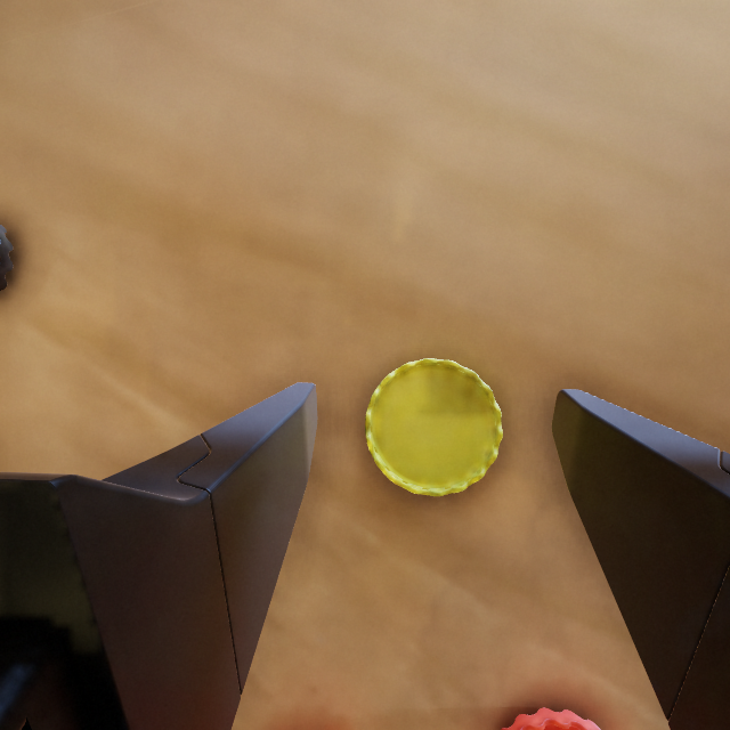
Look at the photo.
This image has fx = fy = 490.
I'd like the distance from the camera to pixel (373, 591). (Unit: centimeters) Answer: 11.8 cm.
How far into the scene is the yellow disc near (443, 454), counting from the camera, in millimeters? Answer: 116 mm.
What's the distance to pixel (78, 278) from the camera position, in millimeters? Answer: 131 mm.
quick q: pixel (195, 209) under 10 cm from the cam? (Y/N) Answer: N.
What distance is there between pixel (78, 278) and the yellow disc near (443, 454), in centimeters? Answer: 10.5 cm.
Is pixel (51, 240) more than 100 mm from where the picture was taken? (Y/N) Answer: Y.
